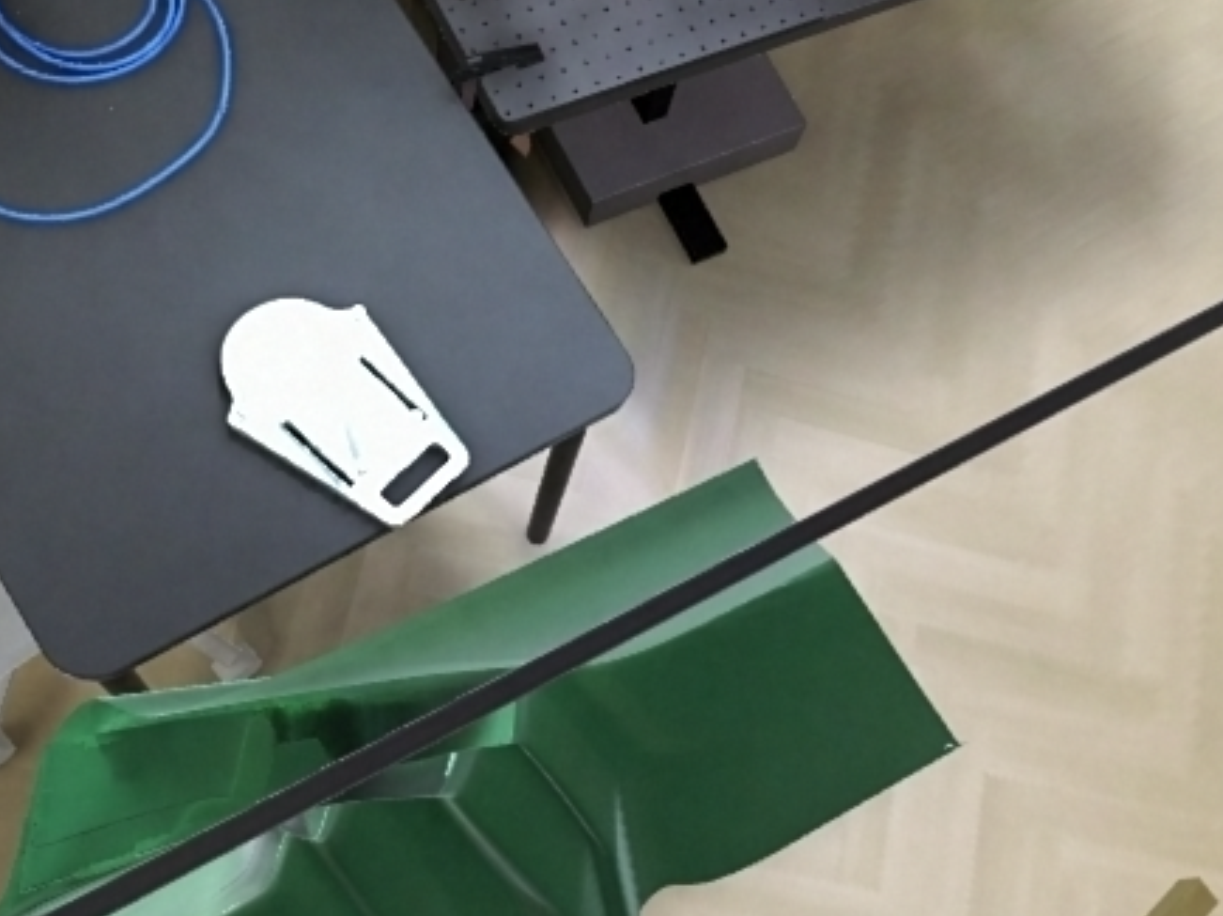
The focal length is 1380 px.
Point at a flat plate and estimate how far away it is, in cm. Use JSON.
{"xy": [305, 393], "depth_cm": 148.0}
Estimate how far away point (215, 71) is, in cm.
158.3
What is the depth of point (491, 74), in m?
1.65
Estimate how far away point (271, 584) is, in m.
1.44
